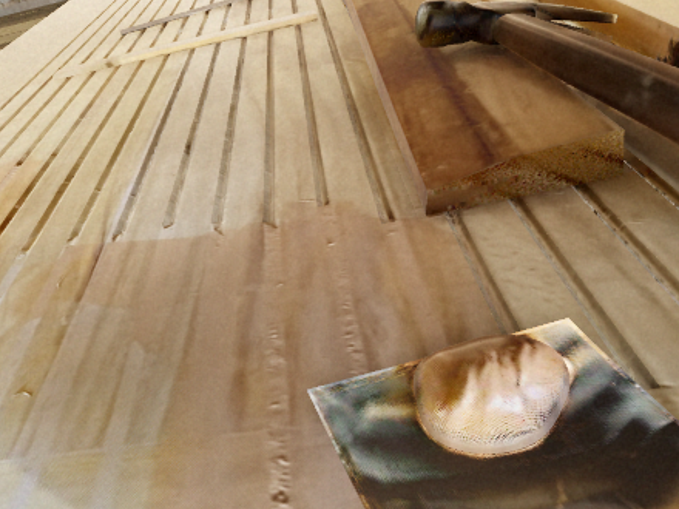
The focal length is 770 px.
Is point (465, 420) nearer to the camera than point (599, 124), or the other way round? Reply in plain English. Point (465, 420), I think.
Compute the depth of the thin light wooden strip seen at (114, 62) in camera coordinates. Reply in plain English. The thin light wooden strip seen at (114, 62) sits about 88.0 cm away.
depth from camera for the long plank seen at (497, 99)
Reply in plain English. About 46.3 cm from the camera.
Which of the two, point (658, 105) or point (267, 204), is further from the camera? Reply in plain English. That's point (267, 204).
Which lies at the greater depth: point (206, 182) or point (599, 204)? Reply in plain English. Point (206, 182), by depth.
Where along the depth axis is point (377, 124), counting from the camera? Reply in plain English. Roughly 53.5 cm from the viewpoint.
